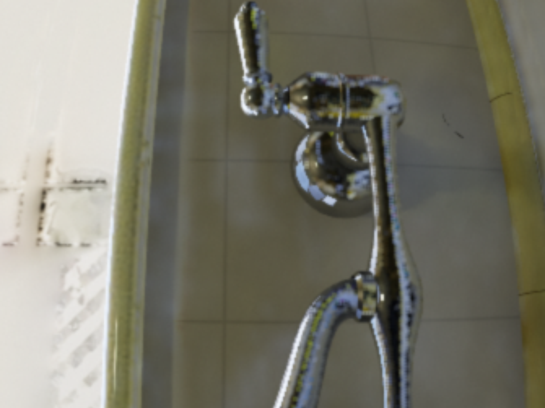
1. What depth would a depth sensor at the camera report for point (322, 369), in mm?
Estimated at 209 mm.
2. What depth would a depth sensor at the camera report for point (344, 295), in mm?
Estimated at 235 mm.
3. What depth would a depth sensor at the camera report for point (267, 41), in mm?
Estimated at 288 mm.
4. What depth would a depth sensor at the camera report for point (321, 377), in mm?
Estimated at 206 mm.
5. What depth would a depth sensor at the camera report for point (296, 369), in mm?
Estimated at 205 mm.
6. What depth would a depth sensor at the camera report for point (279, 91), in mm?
Estimated at 267 mm.
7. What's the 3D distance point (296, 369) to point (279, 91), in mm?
That's roughly 137 mm.
